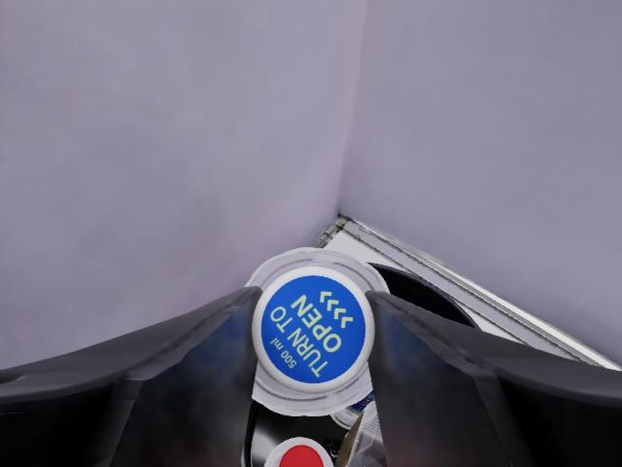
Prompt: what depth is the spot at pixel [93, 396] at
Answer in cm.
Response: Maybe 3.2 cm.

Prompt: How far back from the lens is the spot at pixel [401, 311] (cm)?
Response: It's 7.5 cm away.

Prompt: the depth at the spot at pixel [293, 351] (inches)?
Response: I'd say 3.4 in.

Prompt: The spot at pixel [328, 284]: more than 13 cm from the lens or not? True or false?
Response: False.

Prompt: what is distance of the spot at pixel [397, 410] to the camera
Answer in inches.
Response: It's about 2.8 in away.

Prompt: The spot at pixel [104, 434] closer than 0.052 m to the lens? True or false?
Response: True.

